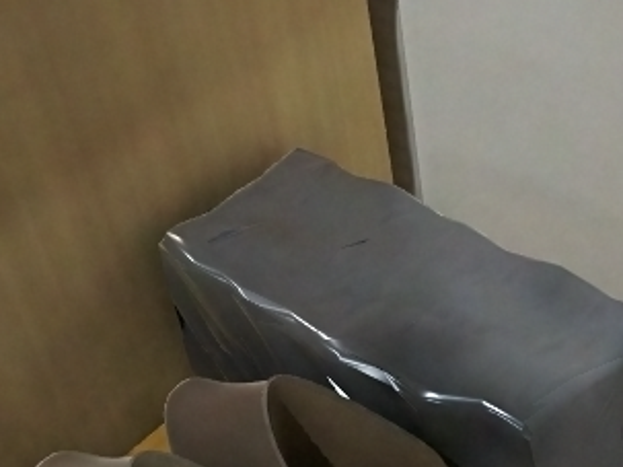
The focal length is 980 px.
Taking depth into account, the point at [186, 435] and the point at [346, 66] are 0.299 m apart.
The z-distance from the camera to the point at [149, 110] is 0.594 m.
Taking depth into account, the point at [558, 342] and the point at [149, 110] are 0.278 m apart.
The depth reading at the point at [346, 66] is 0.717 m.
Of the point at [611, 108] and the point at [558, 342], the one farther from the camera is the point at [611, 108].
